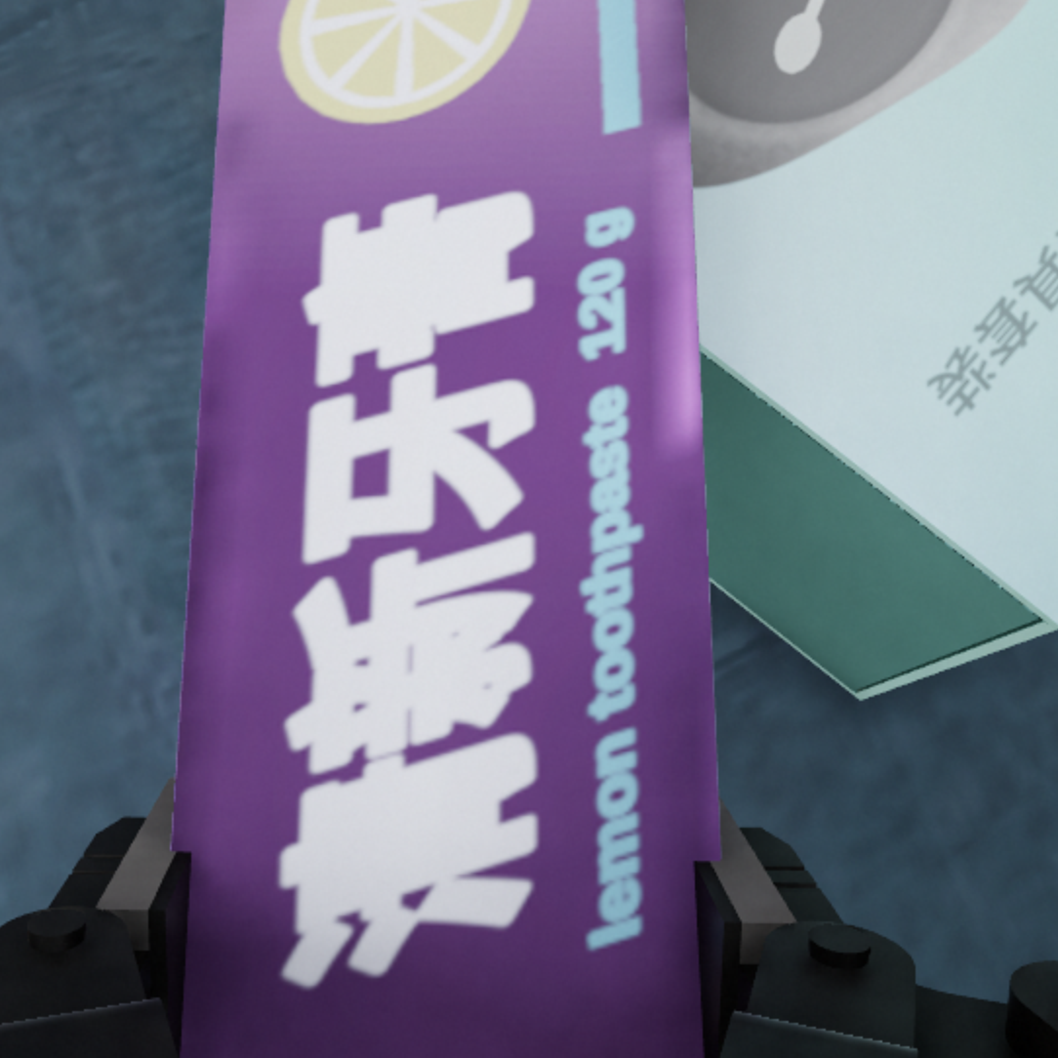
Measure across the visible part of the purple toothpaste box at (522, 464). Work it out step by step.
Actual size ≈ 5.6 cm
Opposite edges: (195, 451), (704, 472)
Size in pixels = √((704 − 195)² + (472 − 451)²) = 509 px
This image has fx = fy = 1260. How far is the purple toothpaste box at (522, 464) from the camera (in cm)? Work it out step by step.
Depth = focal length × actual size / size in pixels = 1260 × 5.6 / 509 = 13.9 cm
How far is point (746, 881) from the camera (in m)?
0.12
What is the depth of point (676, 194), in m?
0.15
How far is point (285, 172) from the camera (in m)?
0.15
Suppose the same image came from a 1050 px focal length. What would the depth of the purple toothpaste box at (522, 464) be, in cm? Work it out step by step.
Depth = focal length × actual size / size in pixels = 1050 × 5.6 / 509 = 11.6 cm
